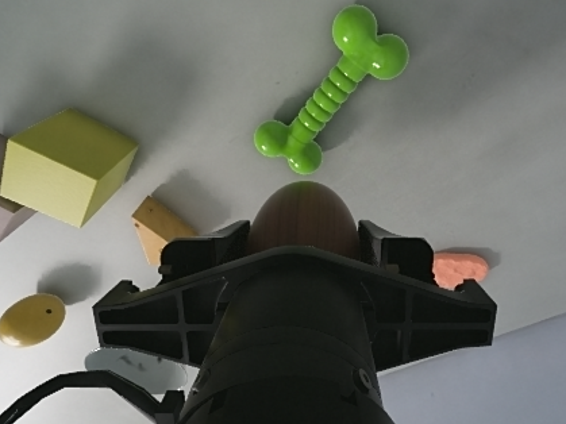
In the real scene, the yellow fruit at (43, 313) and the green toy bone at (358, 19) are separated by 468mm, point to point.
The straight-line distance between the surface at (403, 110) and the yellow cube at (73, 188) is 264mm.
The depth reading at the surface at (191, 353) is 144mm.
